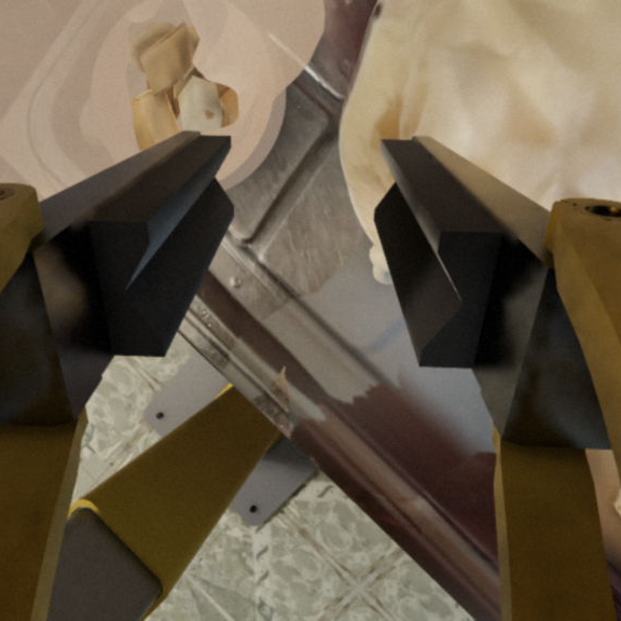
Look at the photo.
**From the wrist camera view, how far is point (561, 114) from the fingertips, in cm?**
13.2 centimetres.

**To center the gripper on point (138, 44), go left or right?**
Left.

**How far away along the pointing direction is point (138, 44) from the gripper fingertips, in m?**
0.263 metres.

